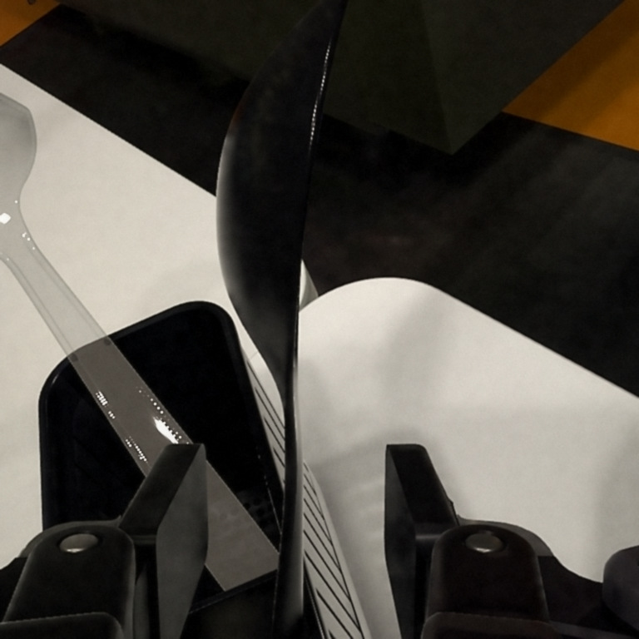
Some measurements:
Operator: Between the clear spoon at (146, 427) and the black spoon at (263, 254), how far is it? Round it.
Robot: Approximately 12 cm.
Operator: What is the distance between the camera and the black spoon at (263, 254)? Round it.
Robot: Roughly 11 cm from the viewpoint.
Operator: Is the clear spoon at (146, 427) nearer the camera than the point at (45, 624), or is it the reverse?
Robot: The nearer one is the point at (45, 624).
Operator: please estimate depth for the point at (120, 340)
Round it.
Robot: I'd say 22 cm.
